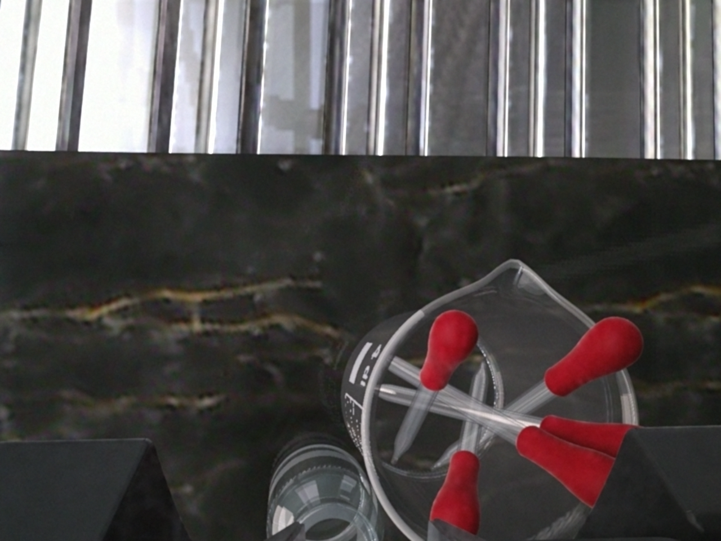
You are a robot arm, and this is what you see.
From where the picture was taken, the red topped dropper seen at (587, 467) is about 0.169 m away.
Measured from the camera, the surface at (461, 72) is 0.316 m away.
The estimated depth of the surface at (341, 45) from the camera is 0.323 m.
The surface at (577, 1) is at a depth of 0.339 m.
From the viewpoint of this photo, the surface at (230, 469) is 0.283 m away.
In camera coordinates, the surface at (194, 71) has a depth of 0.300 m.
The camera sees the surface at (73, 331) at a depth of 0.281 m.
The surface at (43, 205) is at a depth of 0.285 m.
